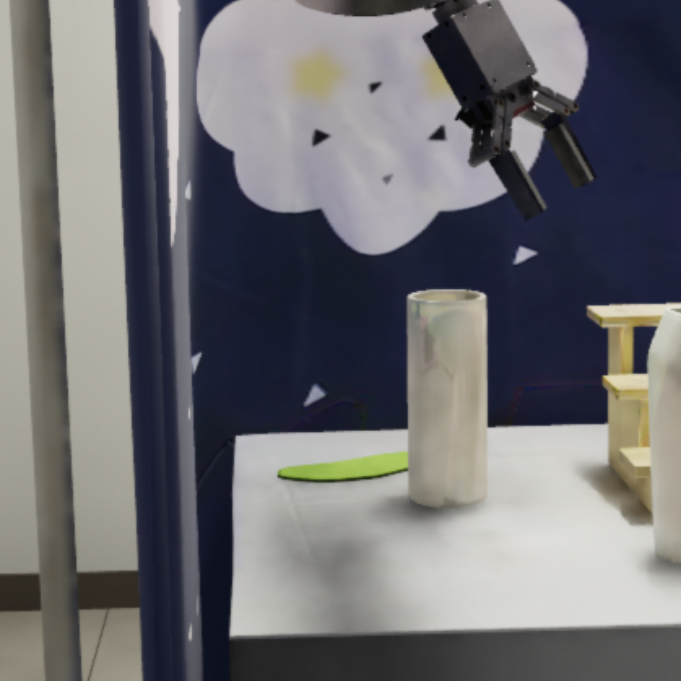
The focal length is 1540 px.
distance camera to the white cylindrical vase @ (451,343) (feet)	4.8
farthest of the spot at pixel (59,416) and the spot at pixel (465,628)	spot at pixel (465,628)
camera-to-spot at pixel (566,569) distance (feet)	4.3
